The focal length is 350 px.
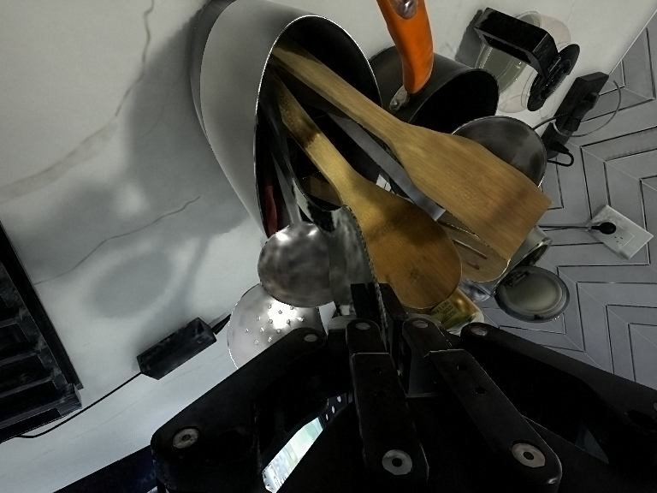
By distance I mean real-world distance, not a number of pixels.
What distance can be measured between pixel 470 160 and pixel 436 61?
215 millimetres

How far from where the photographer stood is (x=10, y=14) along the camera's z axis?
23.7 centimetres

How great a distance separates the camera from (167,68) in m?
0.310

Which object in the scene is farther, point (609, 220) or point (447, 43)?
point (609, 220)

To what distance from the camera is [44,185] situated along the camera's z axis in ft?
1.042

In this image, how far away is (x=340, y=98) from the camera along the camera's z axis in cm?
25.4

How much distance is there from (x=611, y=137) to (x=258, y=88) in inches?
38.55

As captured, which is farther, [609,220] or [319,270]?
[609,220]

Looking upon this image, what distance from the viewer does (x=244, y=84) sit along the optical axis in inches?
8.96

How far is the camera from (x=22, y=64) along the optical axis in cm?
25.7

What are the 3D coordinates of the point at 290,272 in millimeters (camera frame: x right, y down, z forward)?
(-27, 19, 253)

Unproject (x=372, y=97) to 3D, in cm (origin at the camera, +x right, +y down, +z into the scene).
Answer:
(3.3, -11.3, 26.9)

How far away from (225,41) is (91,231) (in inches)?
9.85

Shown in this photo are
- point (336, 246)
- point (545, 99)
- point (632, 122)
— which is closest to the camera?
point (336, 246)

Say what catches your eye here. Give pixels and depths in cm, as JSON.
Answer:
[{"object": "wooden spatula", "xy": [445, 179], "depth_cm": 22.6}, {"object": "silver utensil", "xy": [341, 255], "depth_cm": 19.8}, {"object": "black stovetop", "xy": [50, 371], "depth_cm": 43.5}, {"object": "wooden spoon", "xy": [417, 240], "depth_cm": 24.5}]

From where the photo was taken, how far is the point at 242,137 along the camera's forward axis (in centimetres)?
24.0

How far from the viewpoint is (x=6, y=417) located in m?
0.442

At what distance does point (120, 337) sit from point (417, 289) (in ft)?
1.496
